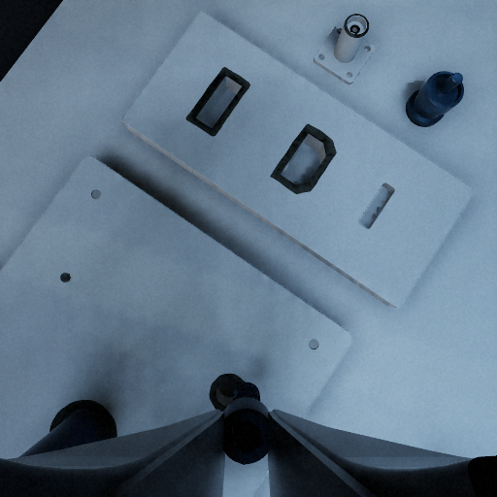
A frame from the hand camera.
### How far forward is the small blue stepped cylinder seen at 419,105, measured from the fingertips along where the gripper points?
Around 6.8 centimeters forward.

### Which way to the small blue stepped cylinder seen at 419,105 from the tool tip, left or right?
I'd say right.

